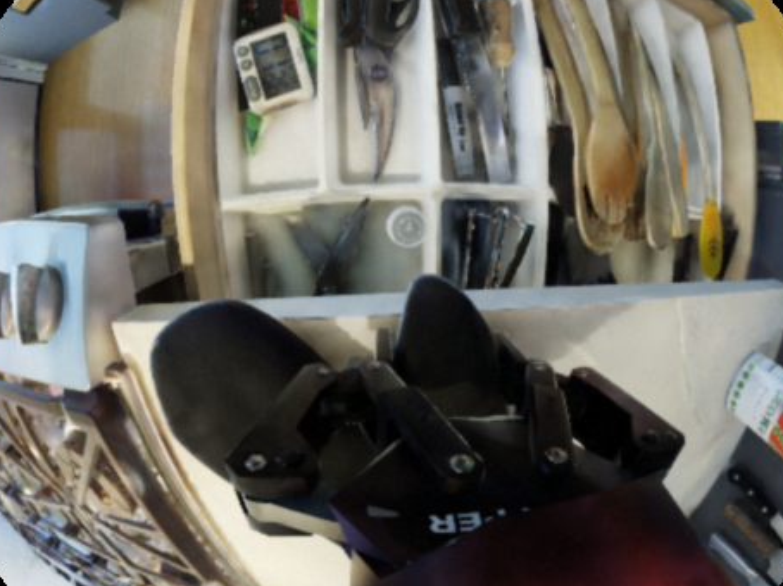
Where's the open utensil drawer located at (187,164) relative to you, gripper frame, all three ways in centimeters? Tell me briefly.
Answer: 17.6 cm left, 11.0 cm up and 7.4 cm forward, gripper frame.
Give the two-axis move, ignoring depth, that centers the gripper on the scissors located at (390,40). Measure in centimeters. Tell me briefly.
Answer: Shift 2.1 cm left and 22.1 cm up.
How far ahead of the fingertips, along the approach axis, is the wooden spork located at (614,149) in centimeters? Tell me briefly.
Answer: 8.8 cm forward.
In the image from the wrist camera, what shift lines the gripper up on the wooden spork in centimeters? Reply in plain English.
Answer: Needs 17.1 cm right and 13.1 cm up to point at the wooden spork.
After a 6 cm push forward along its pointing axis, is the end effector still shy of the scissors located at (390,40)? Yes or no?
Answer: Yes
